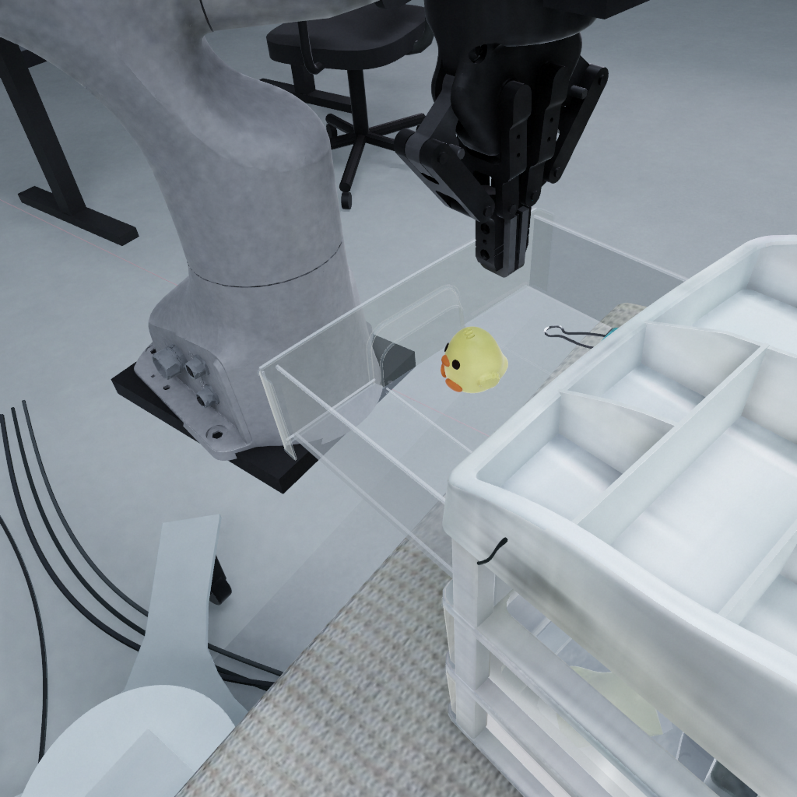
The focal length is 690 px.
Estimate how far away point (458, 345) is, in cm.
37.1
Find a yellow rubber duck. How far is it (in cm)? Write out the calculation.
Position in the image: (486, 368)
Edge pixels: (448, 386), (495, 340)
Size in the image = sqrt((495 - 448)^2 + (386 - 340)^2) = 66 px
Actual size: about 3.6 cm
Distance = focal length * actual size / size in the image = 690 * 3.6 / 66 = 37.6 cm
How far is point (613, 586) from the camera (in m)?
0.19
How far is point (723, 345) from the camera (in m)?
0.27
